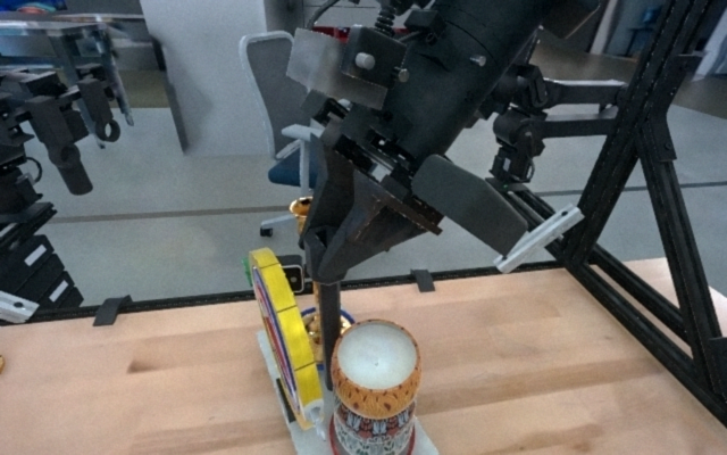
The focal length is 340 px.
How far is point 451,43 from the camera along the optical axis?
0.167 meters

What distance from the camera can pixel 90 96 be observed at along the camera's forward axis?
1.588ft

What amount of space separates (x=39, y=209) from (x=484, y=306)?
0.752 m

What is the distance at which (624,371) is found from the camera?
15.13 inches

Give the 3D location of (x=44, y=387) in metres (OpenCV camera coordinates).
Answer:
(-0.329, 0.165, 0.351)

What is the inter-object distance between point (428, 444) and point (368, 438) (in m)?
0.072

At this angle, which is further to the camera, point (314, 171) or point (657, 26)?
point (314, 171)

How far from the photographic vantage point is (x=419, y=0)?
0.644 ft

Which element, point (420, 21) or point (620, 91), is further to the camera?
point (620, 91)

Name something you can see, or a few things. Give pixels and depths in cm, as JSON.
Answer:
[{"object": "orange candle", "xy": [379, 383], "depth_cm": 21.5}]

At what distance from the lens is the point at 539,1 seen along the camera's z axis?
6.83 inches

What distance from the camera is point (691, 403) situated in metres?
0.355

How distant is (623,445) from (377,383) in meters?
0.277

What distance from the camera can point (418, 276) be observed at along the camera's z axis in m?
0.491

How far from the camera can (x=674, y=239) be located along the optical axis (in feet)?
1.206

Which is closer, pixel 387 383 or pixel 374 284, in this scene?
pixel 387 383

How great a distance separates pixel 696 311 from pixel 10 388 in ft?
2.331

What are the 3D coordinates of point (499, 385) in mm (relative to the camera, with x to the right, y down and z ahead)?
(146, 169, 367)
